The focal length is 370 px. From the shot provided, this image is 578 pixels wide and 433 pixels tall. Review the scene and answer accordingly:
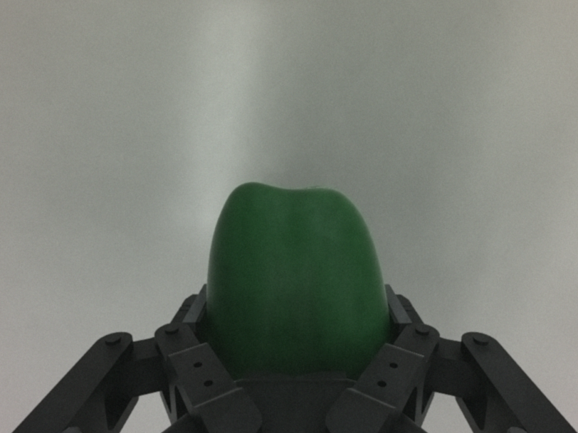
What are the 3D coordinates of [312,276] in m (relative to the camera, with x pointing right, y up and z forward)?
(0.008, -0.020, 0.127)

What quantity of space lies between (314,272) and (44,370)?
0.289m

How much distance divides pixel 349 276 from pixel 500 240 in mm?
192

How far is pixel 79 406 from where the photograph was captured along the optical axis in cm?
10.1

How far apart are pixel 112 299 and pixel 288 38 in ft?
0.756

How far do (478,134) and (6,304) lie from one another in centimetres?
37.2

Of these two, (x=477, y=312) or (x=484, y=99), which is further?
(x=477, y=312)

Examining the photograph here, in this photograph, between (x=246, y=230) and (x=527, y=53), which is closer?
(x=246, y=230)

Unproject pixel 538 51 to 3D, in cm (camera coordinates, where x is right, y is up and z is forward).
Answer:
(16.6, 11.0, 23.4)

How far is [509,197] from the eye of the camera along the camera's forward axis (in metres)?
0.259

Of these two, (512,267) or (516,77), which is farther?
(512,267)

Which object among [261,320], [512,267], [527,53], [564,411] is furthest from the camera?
[564,411]

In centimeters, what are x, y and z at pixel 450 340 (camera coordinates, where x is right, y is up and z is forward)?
(5.9, -4.5, 13.4)

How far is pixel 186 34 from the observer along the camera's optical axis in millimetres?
238

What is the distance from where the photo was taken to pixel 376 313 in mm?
135

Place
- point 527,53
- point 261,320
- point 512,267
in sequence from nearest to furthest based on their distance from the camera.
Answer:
point 261,320, point 527,53, point 512,267

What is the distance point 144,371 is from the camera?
129 mm

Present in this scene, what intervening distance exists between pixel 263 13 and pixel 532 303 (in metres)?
0.289

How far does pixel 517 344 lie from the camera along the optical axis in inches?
11.32

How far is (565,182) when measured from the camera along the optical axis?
255 mm

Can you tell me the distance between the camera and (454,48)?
0.770 feet

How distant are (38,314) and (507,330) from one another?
1.194 feet

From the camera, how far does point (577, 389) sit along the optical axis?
0.972 ft
